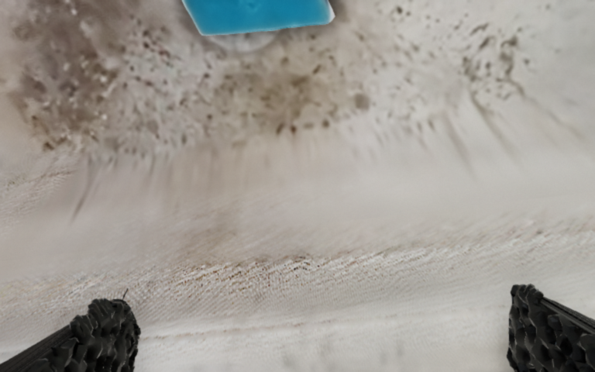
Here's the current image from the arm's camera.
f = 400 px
Point (5, 136) vs point (279, 270): is the first one nearer the camera?
Answer: no
Point (569, 223) vs point (4, 202): is the first one nearer the camera?
Answer: yes
Point (503, 180) vs point (566, 15): is the first one nearer the camera?
Answer: yes
Quick sanity check: point (521, 129) more than 10 in out from the camera?
Answer: no
Calculate the distance from point (503, 180) to point (4, 202). [inches] Leave out the unit.
Answer: 10.2
